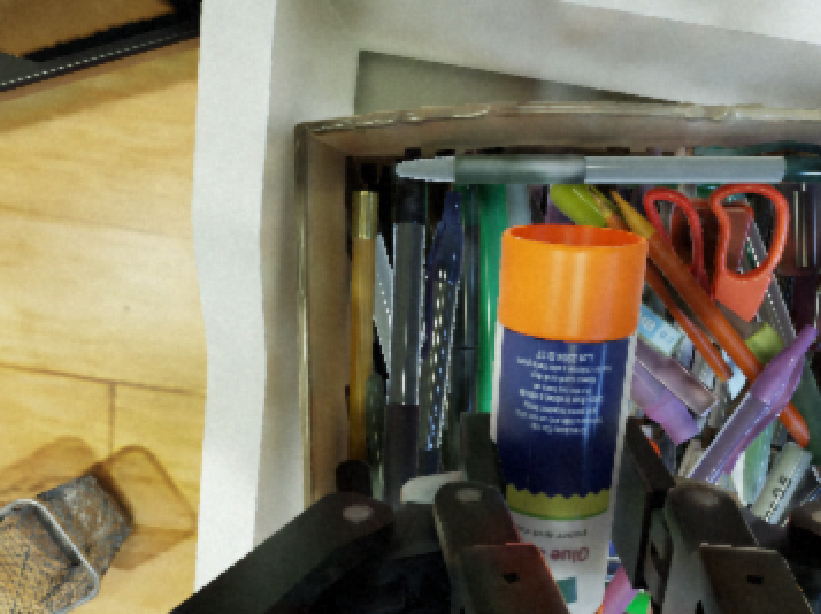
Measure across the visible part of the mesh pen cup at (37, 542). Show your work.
True size ≈ 10.0 cm
Edge pixels: (13, 500), (75, 609)
Size in pixels = √((75 − 13)² + (609 − 500)²) = 125 px
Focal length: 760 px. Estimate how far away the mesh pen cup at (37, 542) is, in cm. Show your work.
Depth = focal length × true size / size in pixels = 760 × 10.0 / 125 = 60.8 cm
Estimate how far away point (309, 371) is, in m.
0.214
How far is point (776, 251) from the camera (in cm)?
24.8
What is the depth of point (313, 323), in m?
0.218
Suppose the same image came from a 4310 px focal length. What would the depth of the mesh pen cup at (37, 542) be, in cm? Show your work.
Depth = focal length × true size / size in pixels = 4310 × 10.0 / 125 = 344.8 cm
